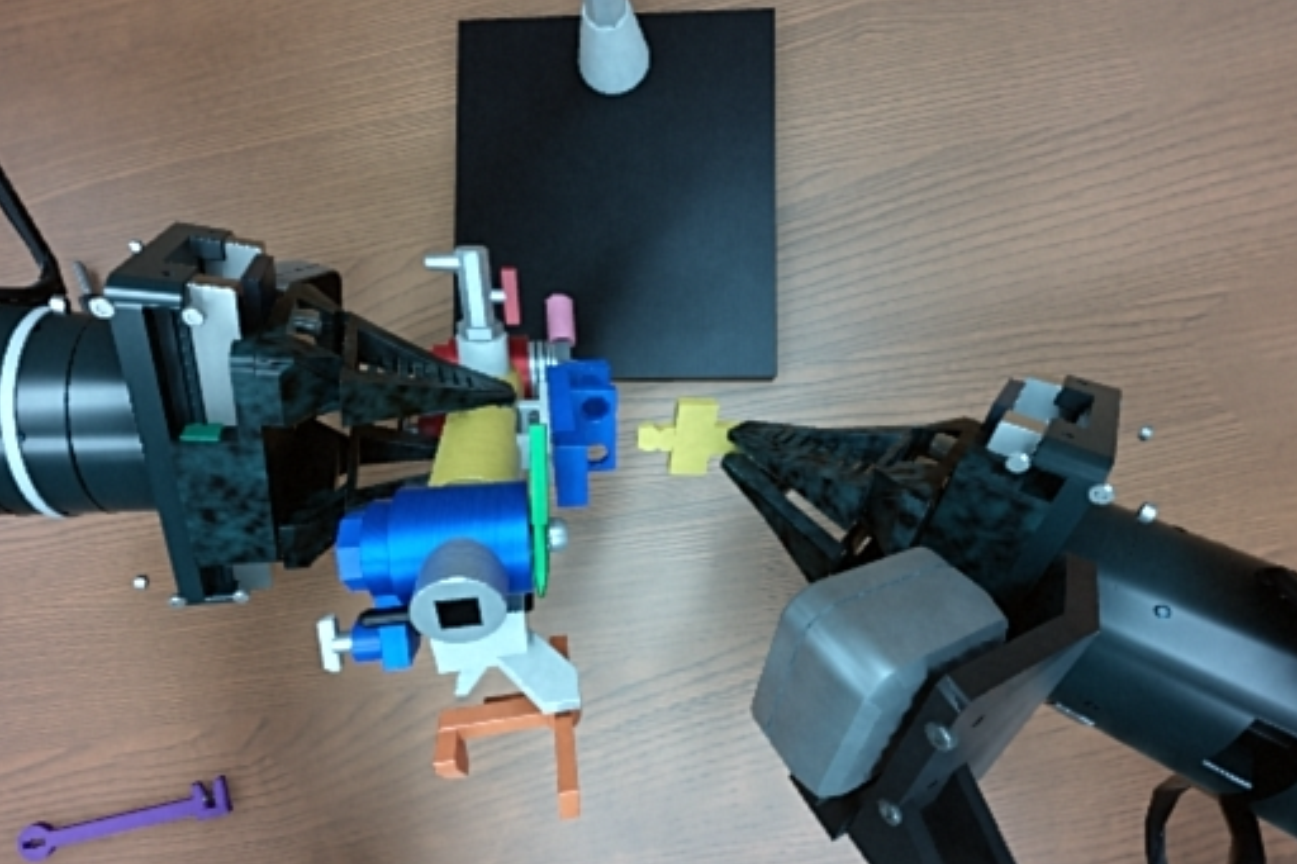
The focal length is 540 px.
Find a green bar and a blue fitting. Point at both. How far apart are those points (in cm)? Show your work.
Green bar: pixel (543, 540), depth: about 14.5 cm
Blue fitting: pixel (358, 530), depth: about 13.9 cm
Difference in the image plane: about 4.6 cm
Depth difference = 14.5 - 13.9 = 0.6 cm
Distance = sqrt(difference in the image plane^2 + depth difference^2) = sqrt(4.6^2 + 0.6^2) = 4.6 cm
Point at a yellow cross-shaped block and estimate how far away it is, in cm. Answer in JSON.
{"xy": [677, 437], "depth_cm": 19.9}
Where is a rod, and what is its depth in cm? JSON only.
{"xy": [198, 801], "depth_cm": 34.3}
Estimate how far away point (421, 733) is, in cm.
34.3
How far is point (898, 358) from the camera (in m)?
0.337
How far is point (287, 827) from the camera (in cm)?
34.5
